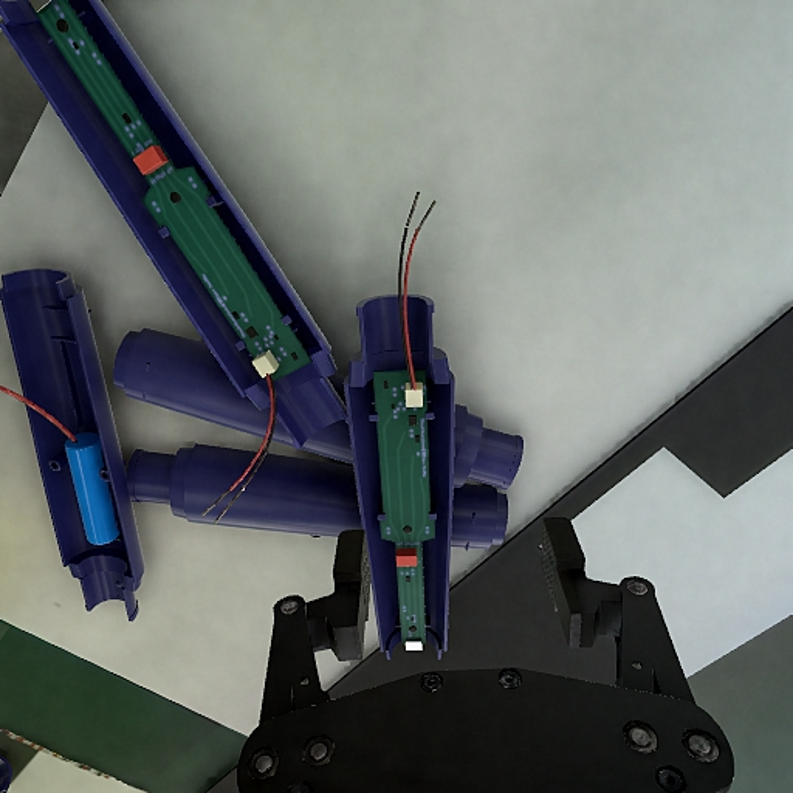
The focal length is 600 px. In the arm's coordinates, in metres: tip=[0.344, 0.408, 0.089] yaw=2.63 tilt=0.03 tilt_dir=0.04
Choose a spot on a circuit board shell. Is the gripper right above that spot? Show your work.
Circuit board shell: at (409, 502)
Going straight down, the gripper lands at: (446, 448)
Gap right in the picture ≈ -0.016 m
Gap up in the picture ≈ -0.024 m
Picture right, in the arm's axes = (cos(yaw), sin(yaw)) = (cos(2.63), sin(2.63)) = (-0.872, 0.490)
Picture up, in the arm's axes = (-sin(yaw), cos(yaw)) = (-0.490, -0.872)
Move = gap right * picture right + gap up * picture up = -0.016 * (-0.872, 0.490) + (-0.024) * (-0.490, -0.872) = (0.026, 0.013) m
New position = tip + move = (0.344, 0.408) + (0.026, 0.013) = (0.370, 0.421) m
Distance to move = sqrt(0.026^2 + 0.013^2) = 0.029 m
Lined up (within 0.02 m)? 0.029 >= 0.02, so no
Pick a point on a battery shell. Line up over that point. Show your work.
Battery shell: at (87, 487)
Going straight down, the gripper lands at: (446, 448)
Gap right in the picture ≈ -0.154 m
Gap up in the picture ≈ -0.016 m
Picture right, in the arm's axes = (cos(yaw), sin(yaw)) = (cos(2.63), sin(2.63)) = (-0.872, 0.490)
Picture up, in the arm's axes = (-sin(yaw), cos(yaw)) = (-0.490, -0.872)
Move = gap right * picture right + gap up * picture up = -0.154 * (-0.872, 0.490) + (-0.016) * (-0.490, -0.872) = (0.142, -0.062) m
New position = tip + move = (0.344, 0.408) + (0.142, -0.062) = (0.486, 0.346) m
Distance to move = sqrt(0.142^2 + (-0.062)^2) = 0.155 m
Lined up already (within 0.02 m)? 0.155 >= 0.02, so no
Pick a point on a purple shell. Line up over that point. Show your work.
Purple shell: at (206, 228)
Going straight down, the gripper lands at: (446, 448)
Gap right in the picture ≈ -0.077 m
Gap up in the picture ≈ 0.086 m
Picture right, in the arm's axes = (cos(yaw), sin(yaw)) = (cos(2.63), sin(2.63)) = (-0.872, 0.490)
Picture up, in the arm's axes = (-sin(yaw), cos(yaw)) = (-0.490, -0.872)
Move = gap right * picture right + gap up * picture up = -0.077 * (-0.872, 0.490) + 0.086 * (-0.490, -0.872) = (0.025, -0.113) m
New position = tip + move = (0.344, 0.408) + (0.025, -0.113) = (0.369, 0.295) m
Distance to move = sqrt(0.025^2 + (-0.113)^2) = 0.116 m
Lined up already (within 0.02 m)? 0.116 >= 0.02, so no
